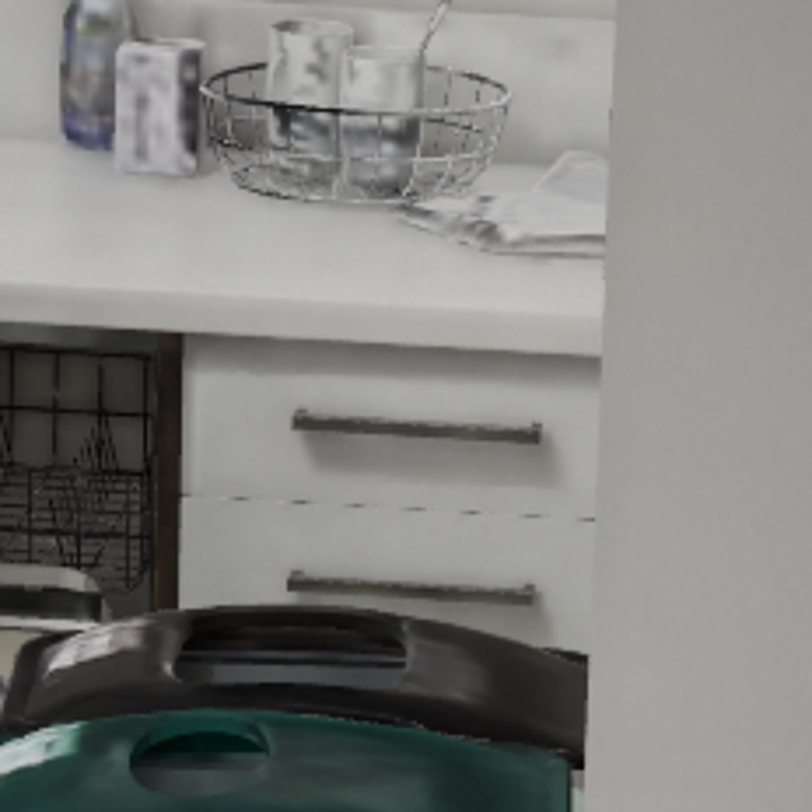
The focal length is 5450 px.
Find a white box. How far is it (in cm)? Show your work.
Location: (145, 64)
Endpoints: (161, 39), (161, 174)
Size in pixels = 174 - 39 = 135 px
Real size: about 13.9 cm
Distance from the camera = focal length * real size / size in pixels = 5450 * 13.9 / 135 = 561.1 cm
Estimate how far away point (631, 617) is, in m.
3.868
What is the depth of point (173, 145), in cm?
563.2
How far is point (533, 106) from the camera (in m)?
5.751
